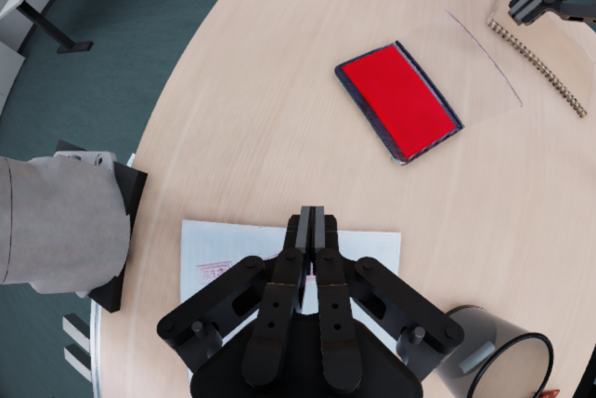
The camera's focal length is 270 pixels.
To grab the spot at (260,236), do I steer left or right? Left
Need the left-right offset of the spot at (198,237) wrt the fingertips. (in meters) 0.117 meters left
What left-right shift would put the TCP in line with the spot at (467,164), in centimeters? 15.4 centimeters right
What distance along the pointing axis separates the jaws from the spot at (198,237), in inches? 2.0 inches
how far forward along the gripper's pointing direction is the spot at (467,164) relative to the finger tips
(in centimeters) 10.3 centimeters
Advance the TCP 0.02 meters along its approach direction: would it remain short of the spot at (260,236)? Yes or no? Yes
